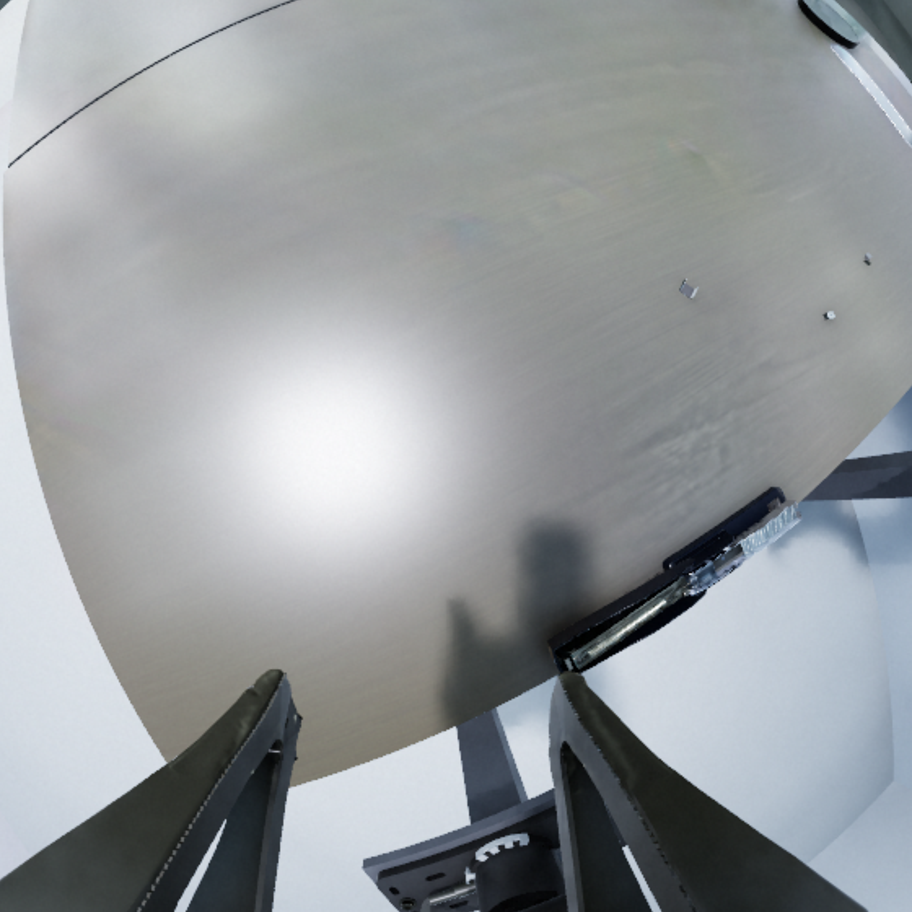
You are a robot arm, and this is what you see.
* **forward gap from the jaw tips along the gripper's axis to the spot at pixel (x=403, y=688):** 14 centimeters
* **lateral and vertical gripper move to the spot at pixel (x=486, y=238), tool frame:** 4 centimeters to the right; 9 centimeters up
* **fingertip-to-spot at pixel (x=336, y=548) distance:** 22 centimeters
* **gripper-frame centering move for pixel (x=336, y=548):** 6 centimeters to the left; 10 centimeters down
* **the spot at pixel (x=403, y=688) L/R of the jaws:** left
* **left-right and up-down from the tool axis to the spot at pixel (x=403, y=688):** 1 centimeter to the left; 18 centimeters down
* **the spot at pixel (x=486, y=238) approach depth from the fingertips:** 29 centimeters
